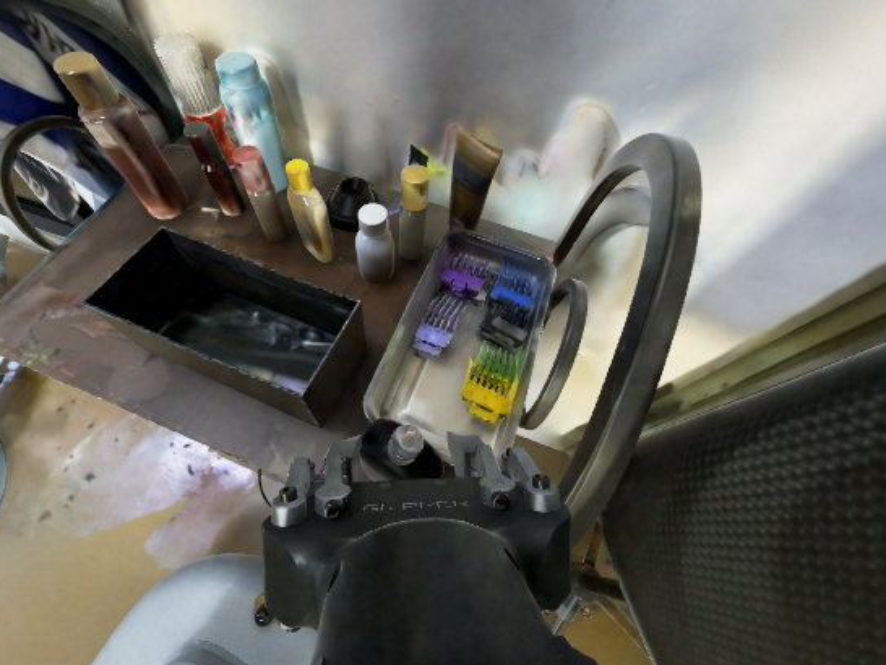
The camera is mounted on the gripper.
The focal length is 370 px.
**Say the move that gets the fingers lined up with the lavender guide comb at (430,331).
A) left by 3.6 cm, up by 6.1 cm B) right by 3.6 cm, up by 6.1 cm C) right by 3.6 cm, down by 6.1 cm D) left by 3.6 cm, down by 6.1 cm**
B

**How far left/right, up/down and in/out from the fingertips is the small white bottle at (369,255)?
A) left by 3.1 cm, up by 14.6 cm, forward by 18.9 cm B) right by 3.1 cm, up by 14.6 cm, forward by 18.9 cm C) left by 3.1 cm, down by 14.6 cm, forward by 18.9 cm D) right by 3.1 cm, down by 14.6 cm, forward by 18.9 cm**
A

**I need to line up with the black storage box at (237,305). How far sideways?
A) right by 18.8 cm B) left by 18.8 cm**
B

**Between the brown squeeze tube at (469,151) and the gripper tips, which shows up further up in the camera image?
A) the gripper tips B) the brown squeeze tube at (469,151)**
B

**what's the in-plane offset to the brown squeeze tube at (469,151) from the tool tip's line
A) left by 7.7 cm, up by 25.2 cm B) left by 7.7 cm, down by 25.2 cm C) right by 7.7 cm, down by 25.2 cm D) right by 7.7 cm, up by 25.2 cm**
D

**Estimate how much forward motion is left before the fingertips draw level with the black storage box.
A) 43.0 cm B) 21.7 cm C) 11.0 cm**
B

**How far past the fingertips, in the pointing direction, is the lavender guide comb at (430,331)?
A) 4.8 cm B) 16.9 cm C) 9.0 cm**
B

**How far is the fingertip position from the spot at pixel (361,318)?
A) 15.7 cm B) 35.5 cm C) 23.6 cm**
A

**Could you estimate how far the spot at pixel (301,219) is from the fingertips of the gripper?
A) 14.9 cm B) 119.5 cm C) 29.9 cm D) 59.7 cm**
C

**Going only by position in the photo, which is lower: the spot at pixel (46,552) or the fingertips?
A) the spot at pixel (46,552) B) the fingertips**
A

